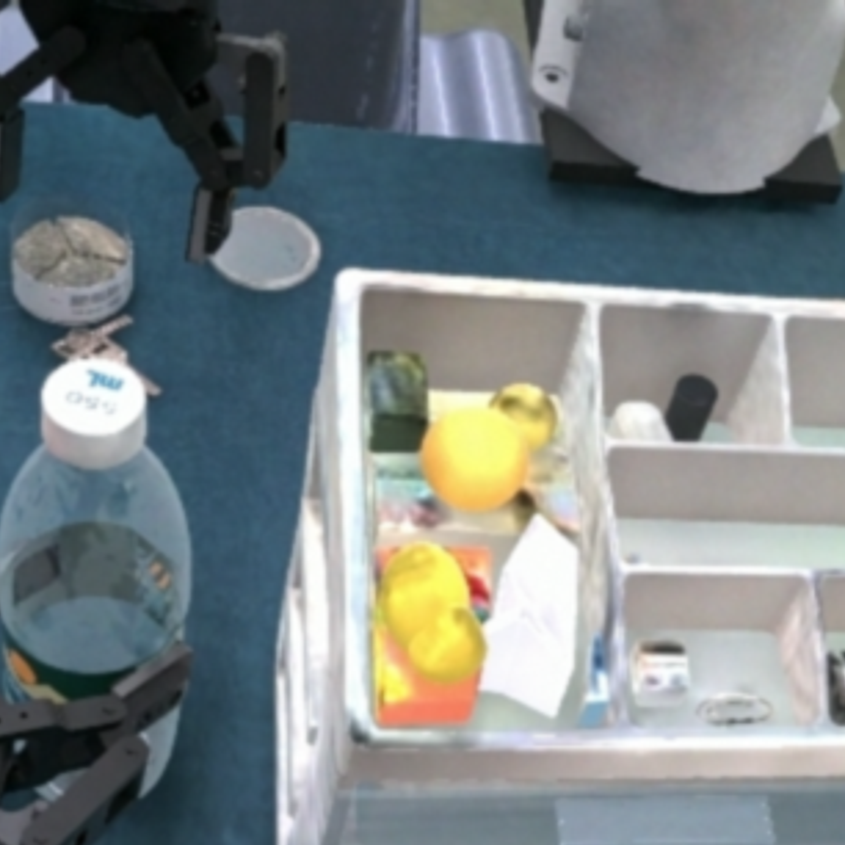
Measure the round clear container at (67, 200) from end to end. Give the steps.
Actual size ≈ 7.0 cm
Endpoints: (71, 191), (71, 325)
Size in the image = 325 - 191 = 134 px
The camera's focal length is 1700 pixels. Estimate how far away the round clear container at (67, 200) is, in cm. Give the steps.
Depth = focal length × actual size / size in the image = 1700 × 7.0 / 134 = 88.8 cm
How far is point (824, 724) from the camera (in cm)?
51.8
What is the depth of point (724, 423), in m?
0.615
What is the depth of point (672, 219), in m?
0.965
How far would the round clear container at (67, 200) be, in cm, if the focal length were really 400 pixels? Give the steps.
Depth = focal length × actual size / size in the image = 400 × 7.0 / 134 = 20.9 cm
